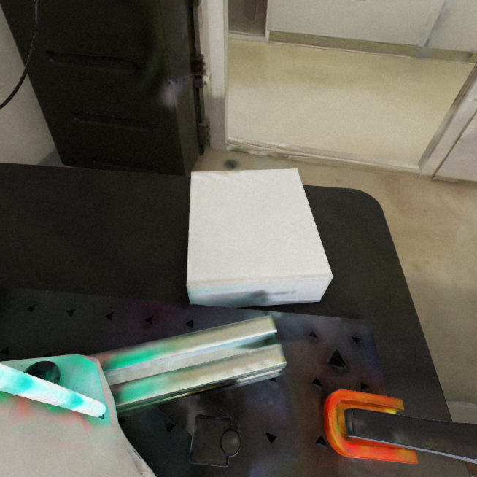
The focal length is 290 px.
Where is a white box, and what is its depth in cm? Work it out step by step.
Location: (284, 296)
Edge pixels: (189, 301), (324, 292)
Apparent size = sqrt((324 - 189)^2 + (301 - 292)^2) = 135 px
True size: about 8.9 cm
Distance = focal length * true size / apparent size = 290 * 8.9 / 135 = 19.1 cm
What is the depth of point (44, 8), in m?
0.861
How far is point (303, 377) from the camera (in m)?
0.162
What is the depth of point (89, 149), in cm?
123.6
